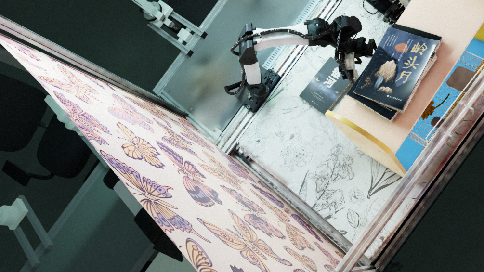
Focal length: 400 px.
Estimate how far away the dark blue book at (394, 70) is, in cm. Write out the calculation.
Actual size ≈ 21.2 cm
Edges: (378, 103), (414, 34)
Apparent size = sqrt((414 - 378)^2 + (103 - 34)^2) = 78 px
Depth = focal length * actual size / apparent size = 400 * 21.2 / 78 = 108.7 cm
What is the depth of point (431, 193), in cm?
139.2
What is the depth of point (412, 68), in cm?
104.6
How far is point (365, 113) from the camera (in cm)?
110.9
